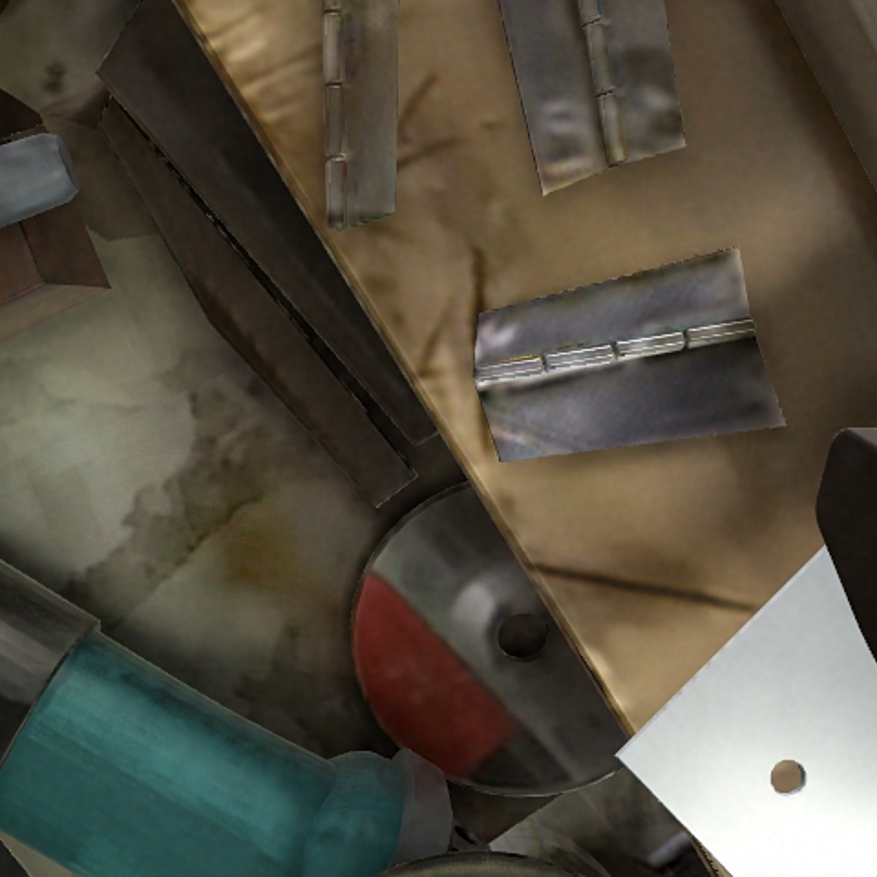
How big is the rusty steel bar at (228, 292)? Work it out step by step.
Actual size ≈ 13.4 cm
Opposite edges: (104, 137), (392, 496)
Size in the image = sqrt((392 - 104)^2 + (496 - 137)^2) = 460 px
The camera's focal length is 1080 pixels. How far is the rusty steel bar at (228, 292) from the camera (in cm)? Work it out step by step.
Distance = focal length * actual size / size in the image = 1080 * 13.4 / 460 = 31.5 cm
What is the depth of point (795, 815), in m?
0.159
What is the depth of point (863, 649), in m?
0.160
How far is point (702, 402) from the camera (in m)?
0.203
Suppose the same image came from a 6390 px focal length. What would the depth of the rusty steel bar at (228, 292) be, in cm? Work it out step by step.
Distance = focal length * actual size / size in the image = 6390 * 13.4 / 460 = 186.1 cm
